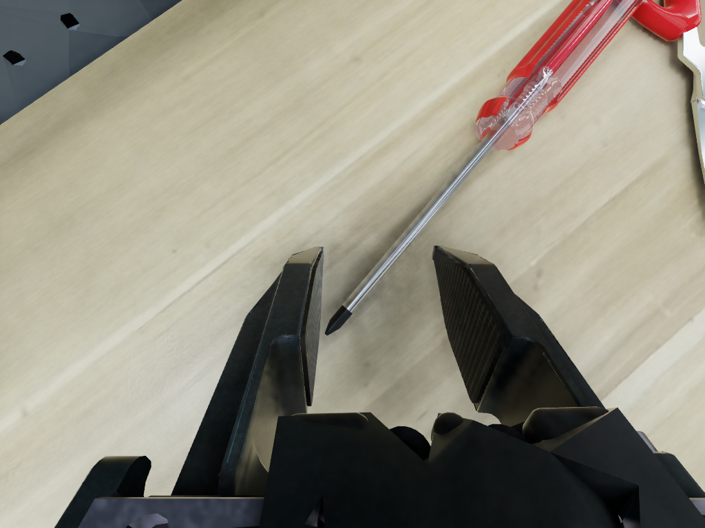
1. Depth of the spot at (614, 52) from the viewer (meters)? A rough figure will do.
Approximately 0.13 m.
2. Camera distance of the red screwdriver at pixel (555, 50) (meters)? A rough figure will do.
Approximately 0.11 m.
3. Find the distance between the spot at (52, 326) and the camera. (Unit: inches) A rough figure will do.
Approximately 5 in.
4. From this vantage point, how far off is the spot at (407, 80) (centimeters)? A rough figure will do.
Approximately 13 cm.
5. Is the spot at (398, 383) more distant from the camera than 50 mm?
Yes.
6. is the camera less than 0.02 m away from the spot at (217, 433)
No.
